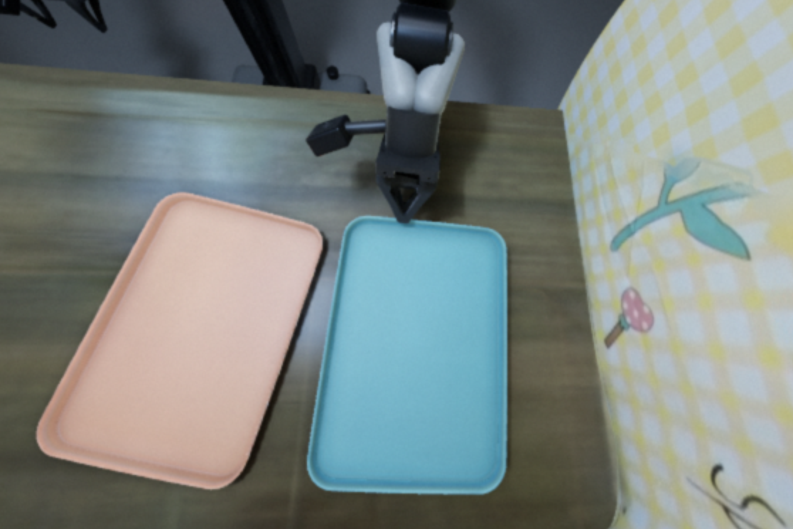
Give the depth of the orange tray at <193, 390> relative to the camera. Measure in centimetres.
~36.2cm.
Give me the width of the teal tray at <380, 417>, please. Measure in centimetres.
~22.0cm.
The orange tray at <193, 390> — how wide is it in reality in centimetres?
~21.8cm.
